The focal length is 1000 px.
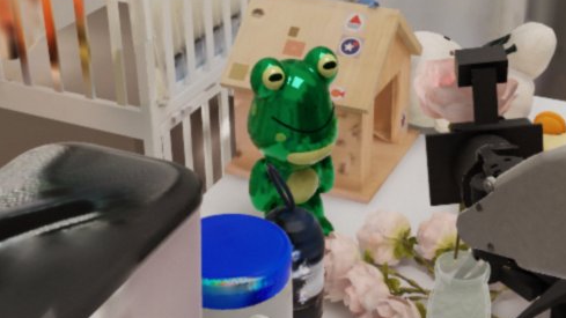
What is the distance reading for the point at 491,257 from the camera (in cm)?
73.6

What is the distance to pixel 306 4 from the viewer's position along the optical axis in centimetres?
143.6

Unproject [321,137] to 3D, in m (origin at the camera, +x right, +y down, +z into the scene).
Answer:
(0.047, -0.027, 1.216)

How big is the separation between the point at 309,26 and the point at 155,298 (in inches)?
27.49

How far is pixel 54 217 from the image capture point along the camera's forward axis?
2.546 ft

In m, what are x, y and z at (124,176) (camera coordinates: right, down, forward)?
(-0.132, 0.014, 0.835)

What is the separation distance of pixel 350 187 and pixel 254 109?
25.9 centimetres

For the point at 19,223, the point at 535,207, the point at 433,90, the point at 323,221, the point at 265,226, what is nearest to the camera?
the point at 535,207

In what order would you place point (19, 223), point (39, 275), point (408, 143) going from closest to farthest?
1. point (39, 275)
2. point (19, 223)
3. point (408, 143)

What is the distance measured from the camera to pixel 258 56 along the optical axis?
4.677ft

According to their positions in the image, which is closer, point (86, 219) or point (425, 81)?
point (86, 219)

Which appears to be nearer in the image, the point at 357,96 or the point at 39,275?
the point at 39,275

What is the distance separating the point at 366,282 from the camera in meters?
1.139

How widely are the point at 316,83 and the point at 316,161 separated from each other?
9.8 cm

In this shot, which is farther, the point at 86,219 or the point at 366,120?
the point at 366,120

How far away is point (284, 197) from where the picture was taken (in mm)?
1074

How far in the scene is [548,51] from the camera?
1.533 metres

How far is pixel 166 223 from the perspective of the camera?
0.795m

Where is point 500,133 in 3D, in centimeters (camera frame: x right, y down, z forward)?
(18.9, -2.2, 85.7)

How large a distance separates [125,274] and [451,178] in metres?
0.300

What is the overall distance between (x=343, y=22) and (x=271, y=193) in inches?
11.39

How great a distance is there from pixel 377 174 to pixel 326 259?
12.75 inches

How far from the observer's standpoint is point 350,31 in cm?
139.6
